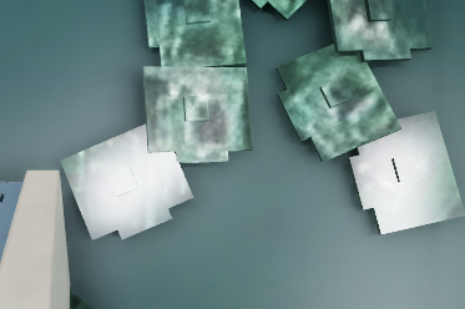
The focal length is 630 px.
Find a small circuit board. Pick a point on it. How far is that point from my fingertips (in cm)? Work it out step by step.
Where the fingertips would meet: at (14, 245), depth ~ 8.4 cm
Small circuit board: at (388, 173), depth ~ 9.3 cm
Ahead = object depth - fingertip depth = 9.3 - 8.4 = 0.9 cm
Right of the fingertips ~ 5.4 cm
Down from the fingertips ~ -1.0 cm
Total distance = sqrt(ahead**2 + right**2 + down**2) = sqrt(0.9**2 + 5.4**2 + (-1.0)**2) = 5.6 cm
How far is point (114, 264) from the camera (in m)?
0.093
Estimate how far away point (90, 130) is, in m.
0.096
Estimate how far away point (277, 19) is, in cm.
9.9
